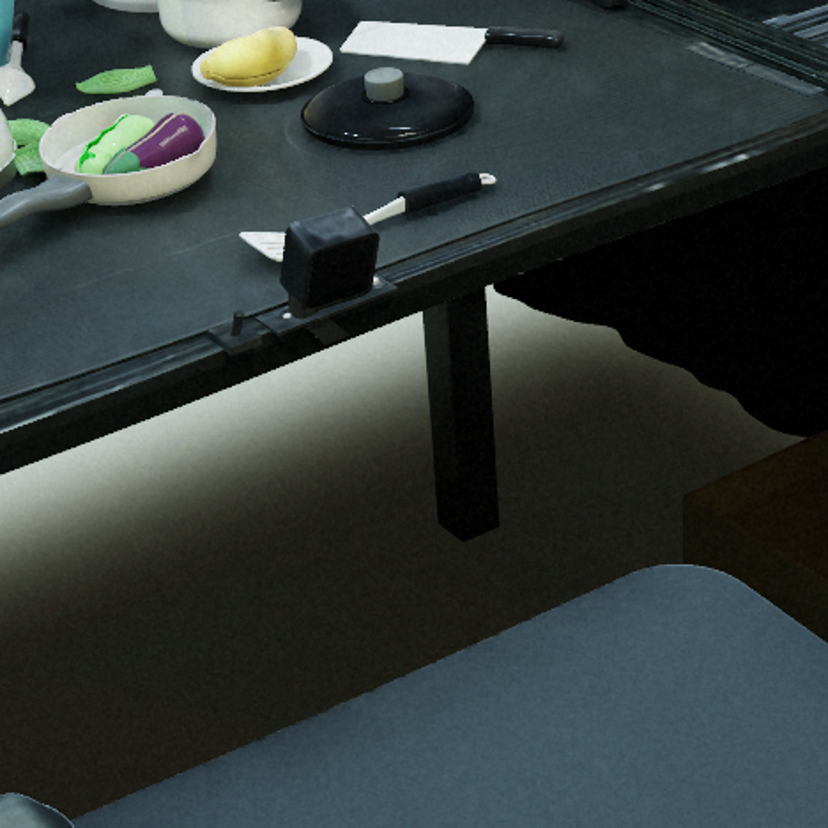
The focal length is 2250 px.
Q1. how long the black round lid @ x=365, y=108 is? Tell me briefly.
A1. Physically, the black round lid @ x=365, y=108 is about 0.12 m in length.

